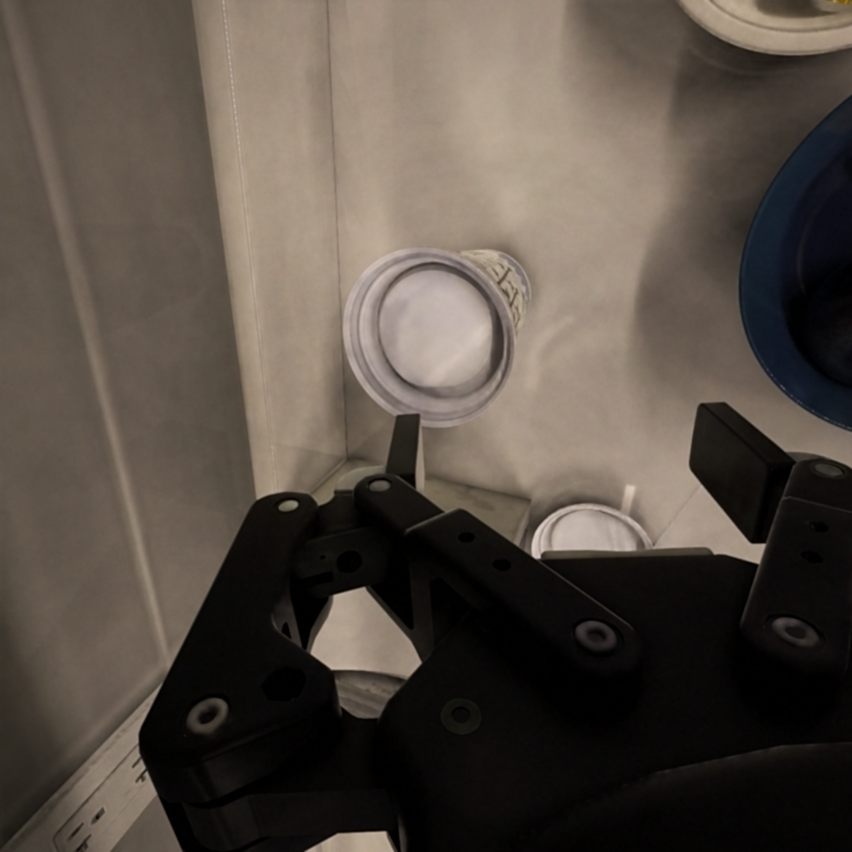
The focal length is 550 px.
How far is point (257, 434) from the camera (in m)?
0.38
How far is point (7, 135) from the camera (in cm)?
21.0
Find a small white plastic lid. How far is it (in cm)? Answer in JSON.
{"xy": [397, 322], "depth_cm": 29.3}
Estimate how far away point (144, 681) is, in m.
0.33
